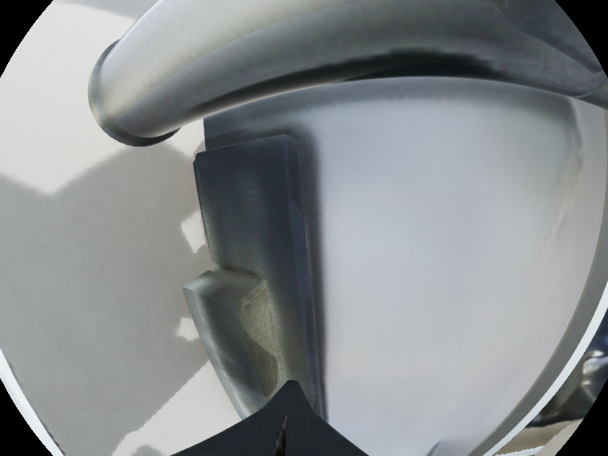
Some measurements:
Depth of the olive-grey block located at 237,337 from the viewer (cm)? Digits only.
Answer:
7.3
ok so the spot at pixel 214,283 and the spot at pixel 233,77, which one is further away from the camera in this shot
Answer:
spot at pixel 214,283
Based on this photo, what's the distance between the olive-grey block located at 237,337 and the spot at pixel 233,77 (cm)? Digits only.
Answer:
7.6
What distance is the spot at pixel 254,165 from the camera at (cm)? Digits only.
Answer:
7.0
